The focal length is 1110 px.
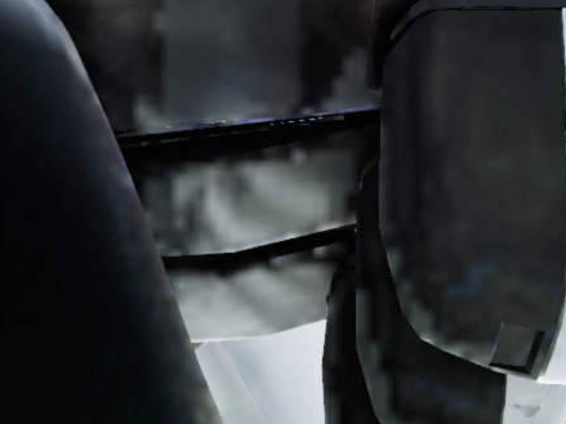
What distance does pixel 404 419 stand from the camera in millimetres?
93

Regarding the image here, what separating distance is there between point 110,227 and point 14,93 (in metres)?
0.01

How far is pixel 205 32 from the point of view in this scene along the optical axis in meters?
0.09

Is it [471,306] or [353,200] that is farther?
[353,200]

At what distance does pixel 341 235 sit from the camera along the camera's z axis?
12.4 centimetres

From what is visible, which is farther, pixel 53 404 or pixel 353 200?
pixel 353 200

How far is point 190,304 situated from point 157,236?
16mm

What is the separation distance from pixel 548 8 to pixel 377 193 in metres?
0.02

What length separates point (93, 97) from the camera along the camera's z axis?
7.8 cm

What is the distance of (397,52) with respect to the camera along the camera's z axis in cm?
8.9

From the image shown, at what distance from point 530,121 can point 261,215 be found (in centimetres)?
3.7

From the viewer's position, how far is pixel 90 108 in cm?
7.5

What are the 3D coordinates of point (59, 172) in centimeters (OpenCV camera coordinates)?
(-1.4, -0.2, 6.8)

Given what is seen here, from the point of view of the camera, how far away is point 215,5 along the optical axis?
0.09m

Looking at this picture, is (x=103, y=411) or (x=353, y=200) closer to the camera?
(x=103, y=411)

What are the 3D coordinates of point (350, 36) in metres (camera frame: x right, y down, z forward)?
(0.006, -0.015, 0.095)

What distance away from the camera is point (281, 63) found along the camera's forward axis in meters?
0.10

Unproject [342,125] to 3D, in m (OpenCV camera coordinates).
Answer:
(0.006, -0.008, 0.106)

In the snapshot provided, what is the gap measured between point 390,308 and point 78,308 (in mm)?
38

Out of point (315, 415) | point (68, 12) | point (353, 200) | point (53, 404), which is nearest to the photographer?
point (53, 404)

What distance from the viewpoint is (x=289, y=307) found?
0.13 meters

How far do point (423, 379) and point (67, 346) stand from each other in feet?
0.13

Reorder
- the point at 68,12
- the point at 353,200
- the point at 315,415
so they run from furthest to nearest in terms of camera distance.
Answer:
the point at 315,415 > the point at 353,200 > the point at 68,12
